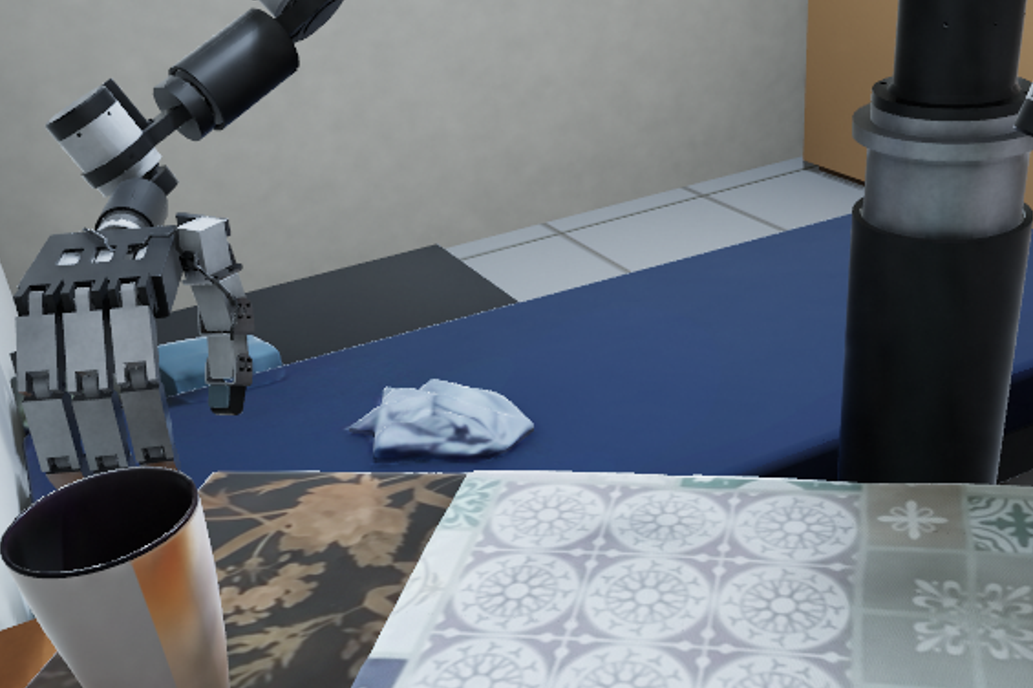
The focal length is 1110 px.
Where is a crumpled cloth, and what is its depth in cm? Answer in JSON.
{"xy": [474, 421], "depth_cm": 166.1}
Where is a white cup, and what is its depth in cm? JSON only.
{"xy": [130, 637], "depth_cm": 52.0}
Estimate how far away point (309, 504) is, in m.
0.771
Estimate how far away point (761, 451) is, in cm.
161.8
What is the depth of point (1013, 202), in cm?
94.4
